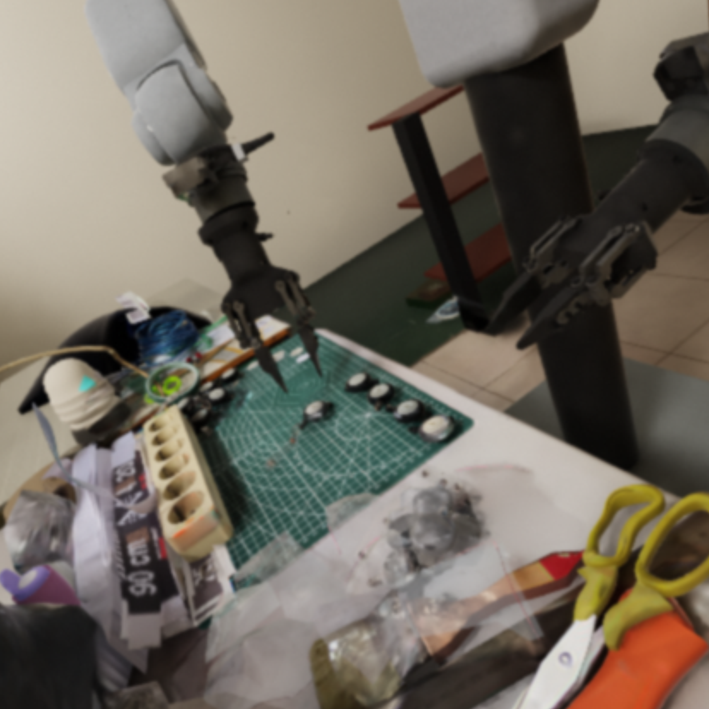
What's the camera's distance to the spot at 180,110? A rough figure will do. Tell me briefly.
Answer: Close to 51 centimetres.
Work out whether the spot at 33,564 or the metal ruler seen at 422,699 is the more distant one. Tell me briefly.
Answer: Probably the spot at 33,564.
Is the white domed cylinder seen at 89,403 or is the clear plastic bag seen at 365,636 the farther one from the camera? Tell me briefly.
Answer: The white domed cylinder is farther.
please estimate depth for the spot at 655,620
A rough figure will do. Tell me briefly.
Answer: That's 26 centimetres.
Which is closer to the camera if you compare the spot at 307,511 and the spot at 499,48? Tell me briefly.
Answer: It looks like the spot at 307,511 is nearer.
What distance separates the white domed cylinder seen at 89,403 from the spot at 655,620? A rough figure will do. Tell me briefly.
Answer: Close to 72 centimetres.
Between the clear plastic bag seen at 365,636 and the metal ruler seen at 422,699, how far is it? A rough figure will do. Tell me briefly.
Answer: My estimate is 5 centimetres.
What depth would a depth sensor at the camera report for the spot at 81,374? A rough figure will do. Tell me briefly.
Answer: Approximately 72 centimetres.
